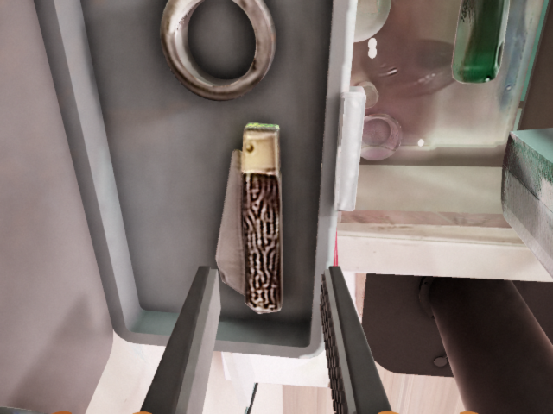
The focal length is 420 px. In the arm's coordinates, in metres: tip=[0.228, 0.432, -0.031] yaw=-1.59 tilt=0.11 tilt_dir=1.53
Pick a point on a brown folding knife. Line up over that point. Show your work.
Brown folding knife: at (245, 272)
Going straight down, the gripper lands at: (279, 238)
Offset right in the image ≈ -0.018 m
Offset up in the image ≈ -0.021 m
Image right, in the arm's axes = (cos(yaw), sin(yaw)) = (cos(-1.59), sin(-1.59)) = (-0.019, -1.000)
Image up, in the arm's axes = (-sin(yaw), cos(yaw)) = (1.000, -0.019)
Move = offset right × image right + offset up × image up = -0.018 × (-0.019, -1.000) + (-0.021) × (1.000, -0.019) = (-0.021, 0.018) m
Target = tip + move = (0.228, 0.432) + (-0.021, 0.018) = (0.207, 0.450) m
Distance to move = √((-0.021)² + 0.018²) = 0.028 m
Already lined up (within 0.02 m)? 0.028 ≥ 0.02, so no
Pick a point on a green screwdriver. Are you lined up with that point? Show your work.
Green screwdriver: at (479, 60)
Going straight down, the gripper lands at: (279, 238)
Offset right in the image ≈ 0.095 m
Offset up in the image ≈ 0.074 m
Image right, in the arm's axes = (cos(yaw), sin(yaw)) = (cos(-1.59), sin(-1.59)) = (-0.019, -1.000)
Image up, in the arm's axes = (-sin(yaw), cos(yaw)) = (1.000, -0.019)
Move = offset right × image right + offset up × image up = 0.095 × (-0.019, -1.000) + 0.074 × (1.000, -0.019) = (0.072, -0.096) m
Target = tip + move = (0.228, 0.432) + (0.072, -0.096) = (0.300, 0.336) m
Distance to move = √(0.072² + (-0.096)²) = 0.120 m
Lined up (within 0.02 m)? 0.120 ≥ 0.02, so no
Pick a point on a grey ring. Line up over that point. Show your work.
Grey ring: at (266, 31)
Going straight down, the gripper lands at: (279, 238)
Offset right in the image ≈ -0.005 m
Offset up in the image ≈ 0.092 m
Image right, in the arm's axes = (cos(yaw), sin(yaw)) = (cos(-1.59), sin(-1.59)) = (-0.019, -1.000)
Image up, in the arm's axes = (-sin(yaw), cos(yaw)) = (1.000, -0.019)
Move = offset right × image right + offset up × image up = -0.005 × (-0.019, -1.000) + 0.092 × (1.000, -0.019) = (0.092, 0.003) m
Target = tip + move = (0.228, 0.432) + (0.092, 0.003) = (0.320, 0.435) m
Distance to move = √(0.092² + 0.003²) = 0.092 m
Already lined up (within 0.02 m)? 0.092 ≥ 0.02, so no
